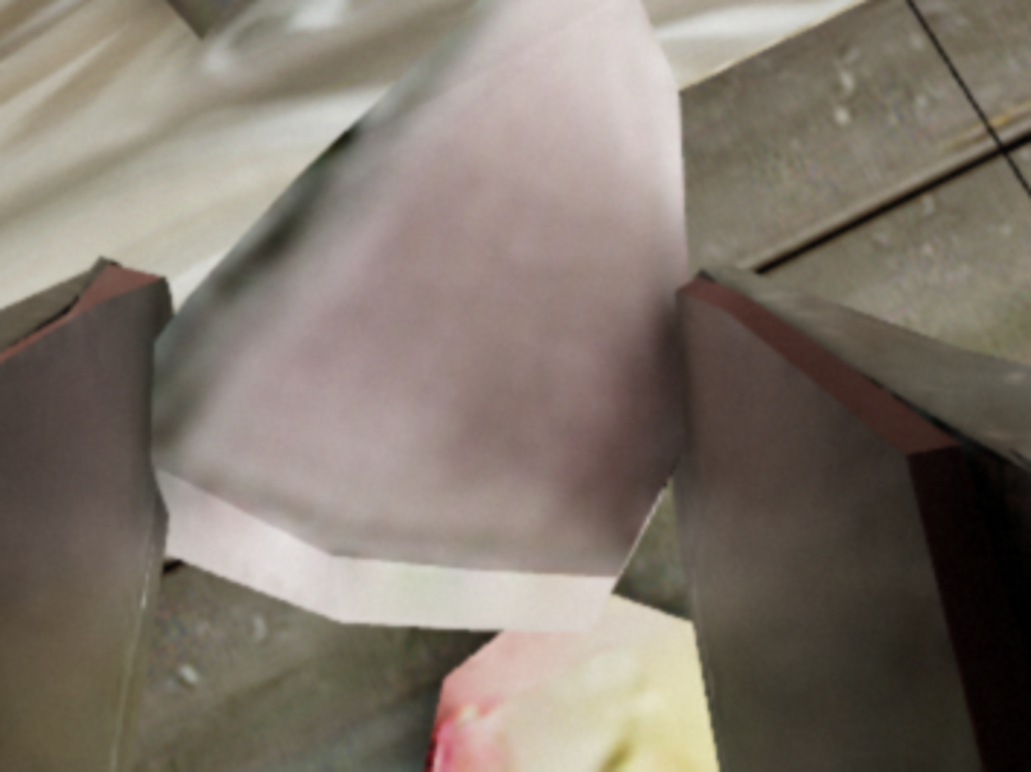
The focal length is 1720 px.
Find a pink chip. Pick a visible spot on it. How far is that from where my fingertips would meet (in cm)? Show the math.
Where the fingertips would meet: at (410, 255), depth ≈ 12.3 cm
Pink chip: at (307, 420), depth ≈ 12.0 cm
Forward = object depth - fingertip depth = 12.0 - 12.3 = -0.3 cm
Right of the fingertips ≈ -0.7 cm
Down from the fingertips ≈ 1.1 cm
Total distance = √(forward² + right² + down²) = √((-0.3)² + (-0.7)² + 1.1²) = 1.3 cm
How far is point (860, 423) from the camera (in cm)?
7.3
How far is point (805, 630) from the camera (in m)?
0.086
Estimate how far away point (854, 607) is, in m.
0.076
